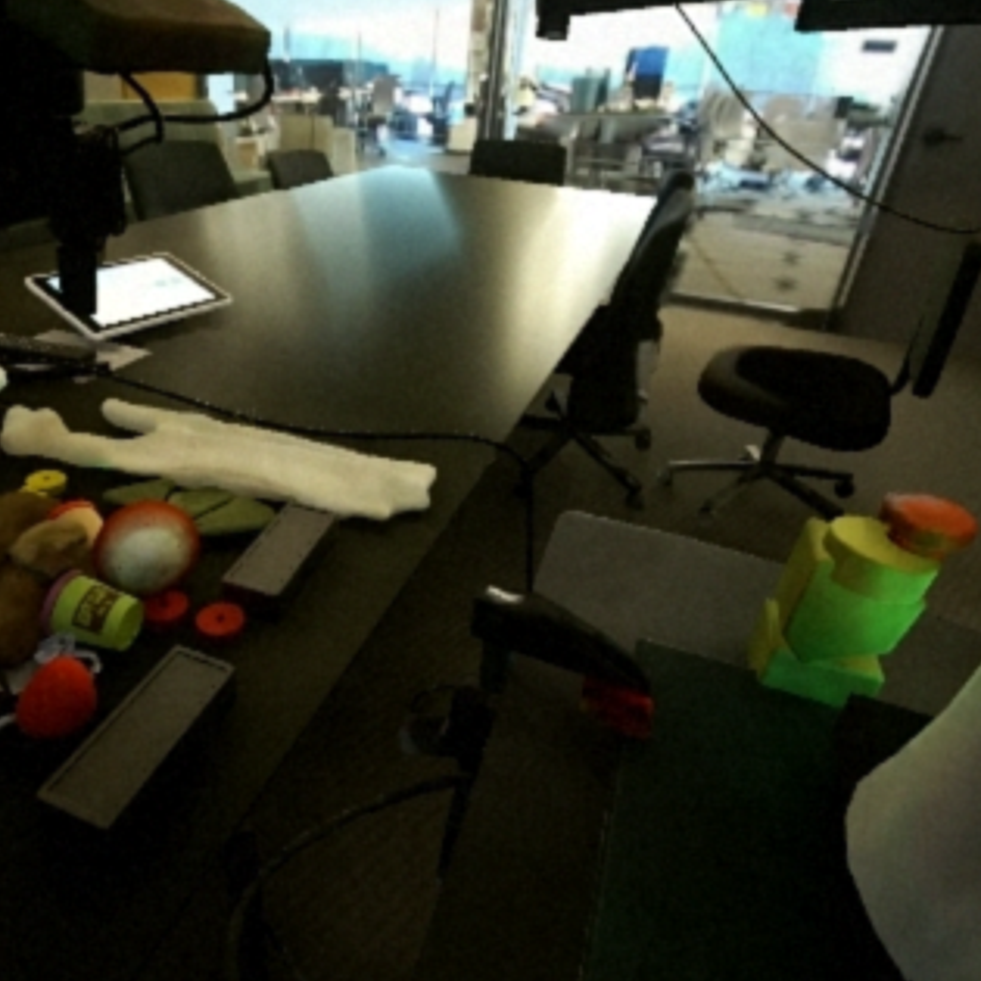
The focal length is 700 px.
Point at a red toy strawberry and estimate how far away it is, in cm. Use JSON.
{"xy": [45, 702], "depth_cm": 42.8}
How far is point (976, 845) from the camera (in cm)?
19.9
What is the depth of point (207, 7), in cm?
30.7
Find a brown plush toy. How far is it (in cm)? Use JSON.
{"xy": [14, 540], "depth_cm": 53.2}
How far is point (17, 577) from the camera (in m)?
0.506
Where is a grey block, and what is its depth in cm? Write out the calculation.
Pixel: (297, 552)
Endpoints: (255, 539), (310, 579)
Apparent size = √((310 - 255)² + (579 - 539)²) = 68 px
Real size ≈ 5.8 cm
Distance from the camera = focal length × real size / apparent size = 700 × 5.8 / 68 = 59.7 cm
